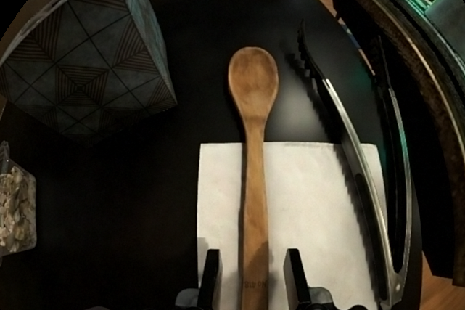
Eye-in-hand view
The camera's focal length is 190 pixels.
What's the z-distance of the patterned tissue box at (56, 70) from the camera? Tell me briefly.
Roughly 2.5 inches from the viewpoint.
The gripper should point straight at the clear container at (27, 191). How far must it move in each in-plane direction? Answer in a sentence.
Move 10.6 inches left and 0.8 inches up to align with the clear container at (27, 191).
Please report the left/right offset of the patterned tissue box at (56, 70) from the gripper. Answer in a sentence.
I'd say 4.7 inches left.
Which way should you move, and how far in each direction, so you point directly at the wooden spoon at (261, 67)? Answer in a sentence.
Correction is 0.4 inches right and 4.4 inches up.
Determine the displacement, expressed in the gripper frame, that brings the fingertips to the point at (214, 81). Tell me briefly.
Roughly 1.4 inches left, 3.8 inches up and 4.7 inches forward.
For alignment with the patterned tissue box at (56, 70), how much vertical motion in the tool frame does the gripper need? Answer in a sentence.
Jog 4.9 inches up.
